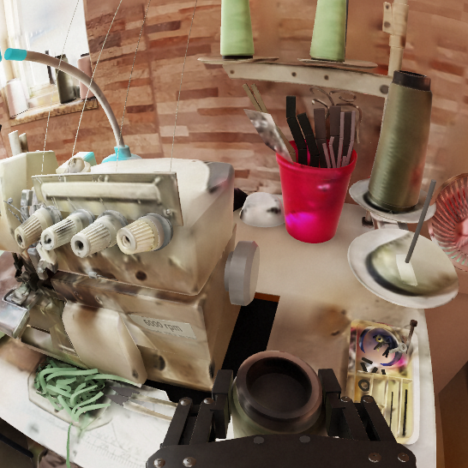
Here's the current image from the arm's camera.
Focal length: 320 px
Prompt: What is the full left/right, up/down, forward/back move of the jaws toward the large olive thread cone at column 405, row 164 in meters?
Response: About 0.161 m right, 0.140 m up and 0.215 m forward.

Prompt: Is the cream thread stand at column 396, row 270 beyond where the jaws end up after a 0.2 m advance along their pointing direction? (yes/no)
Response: No.

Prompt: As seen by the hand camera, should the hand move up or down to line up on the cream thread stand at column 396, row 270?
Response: Nudge it up.

